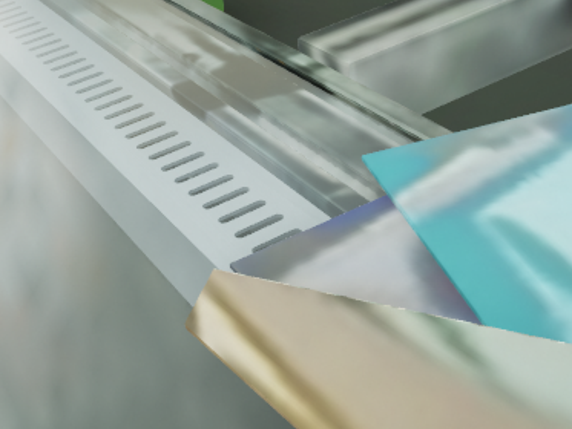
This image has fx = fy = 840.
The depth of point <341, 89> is 35 cm.
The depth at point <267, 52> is 39 cm.
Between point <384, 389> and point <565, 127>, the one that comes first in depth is point <384, 389>.
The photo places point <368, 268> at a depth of 24 cm.
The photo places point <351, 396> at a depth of 18 cm.
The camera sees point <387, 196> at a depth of 26 cm.
